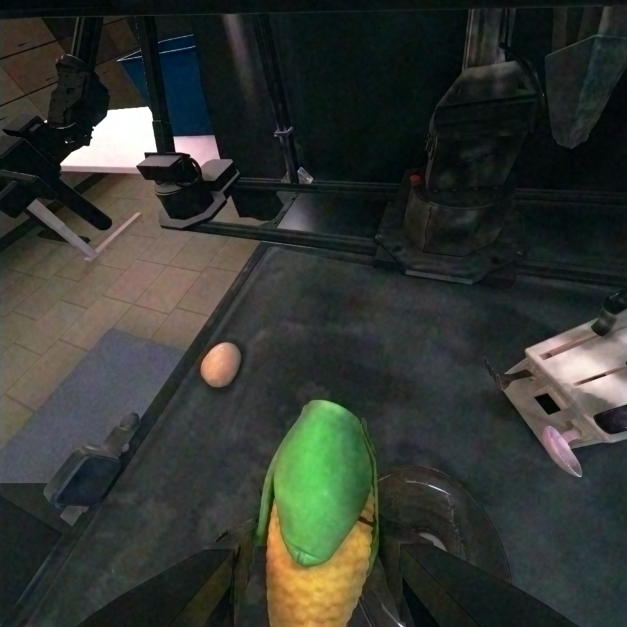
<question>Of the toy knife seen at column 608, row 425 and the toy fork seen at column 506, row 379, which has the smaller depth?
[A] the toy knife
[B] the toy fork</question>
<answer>[A] the toy knife</answer>
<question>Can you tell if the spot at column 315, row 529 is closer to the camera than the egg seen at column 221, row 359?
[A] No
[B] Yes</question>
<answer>[B] Yes</answer>
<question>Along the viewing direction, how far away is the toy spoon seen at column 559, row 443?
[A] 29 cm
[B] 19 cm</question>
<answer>[B] 19 cm</answer>
